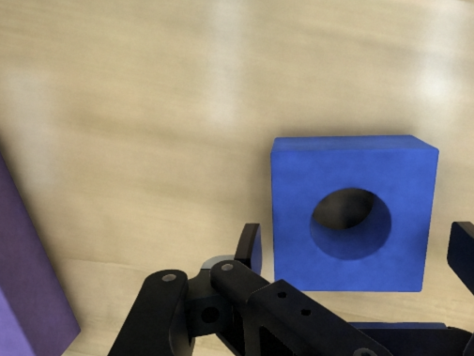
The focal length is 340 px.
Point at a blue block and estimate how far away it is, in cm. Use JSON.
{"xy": [389, 249], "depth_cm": 16.5}
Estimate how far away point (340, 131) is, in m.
0.186
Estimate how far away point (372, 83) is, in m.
0.177
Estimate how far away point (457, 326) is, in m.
0.221
